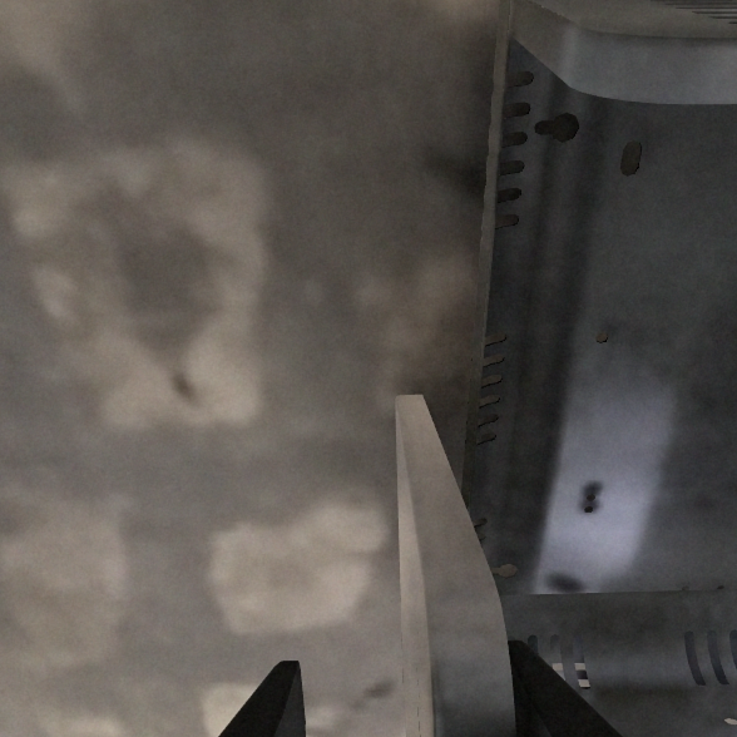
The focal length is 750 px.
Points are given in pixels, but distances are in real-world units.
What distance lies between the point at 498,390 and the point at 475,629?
0.181 m

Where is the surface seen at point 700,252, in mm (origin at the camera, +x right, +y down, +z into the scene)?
(105, -37, 236)

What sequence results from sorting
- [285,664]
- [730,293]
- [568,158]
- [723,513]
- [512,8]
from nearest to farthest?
1. [285,664]
2. [512,8]
3. [568,158]
4. [730,293]
5. [723,513]

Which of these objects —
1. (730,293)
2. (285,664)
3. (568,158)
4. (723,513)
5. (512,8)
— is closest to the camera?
(285,664)

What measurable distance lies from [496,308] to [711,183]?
2.90 inches

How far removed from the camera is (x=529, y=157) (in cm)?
22.1

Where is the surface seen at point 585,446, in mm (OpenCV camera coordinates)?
(80, 29, 276)

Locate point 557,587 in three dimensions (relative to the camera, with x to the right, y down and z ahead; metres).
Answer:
(0.079, 0.092, 0.313)

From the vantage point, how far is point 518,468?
0.281 metres

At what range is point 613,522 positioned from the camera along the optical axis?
295 mm

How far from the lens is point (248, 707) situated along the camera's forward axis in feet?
0.296

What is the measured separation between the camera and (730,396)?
264 millimetres

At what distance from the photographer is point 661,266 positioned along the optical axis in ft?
0.784

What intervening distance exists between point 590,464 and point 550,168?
115 mm

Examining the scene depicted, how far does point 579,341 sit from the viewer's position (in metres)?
0.253

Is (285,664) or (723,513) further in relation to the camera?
(723,513)

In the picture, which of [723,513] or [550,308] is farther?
[723,513]

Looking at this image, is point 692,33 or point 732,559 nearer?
point 692,33

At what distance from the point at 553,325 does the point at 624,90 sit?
5.57 inches

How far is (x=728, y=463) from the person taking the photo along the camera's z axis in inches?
11.01

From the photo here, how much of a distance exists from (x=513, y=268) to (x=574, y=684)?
15.0 centimetres

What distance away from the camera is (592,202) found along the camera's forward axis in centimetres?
22.8

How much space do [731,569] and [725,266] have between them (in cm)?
14.0
